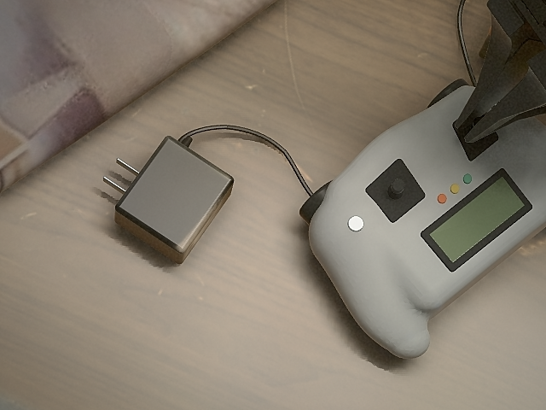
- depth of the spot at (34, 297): 0.948 meters
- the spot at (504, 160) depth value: 0.951 meters
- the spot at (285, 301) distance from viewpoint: 0.961 meters
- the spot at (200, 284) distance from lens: 0.959 meters
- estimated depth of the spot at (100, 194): 0.968 meters
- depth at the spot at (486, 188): 0.944 meters
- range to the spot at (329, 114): 0.994 meters
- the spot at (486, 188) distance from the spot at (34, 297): 0.250 meters
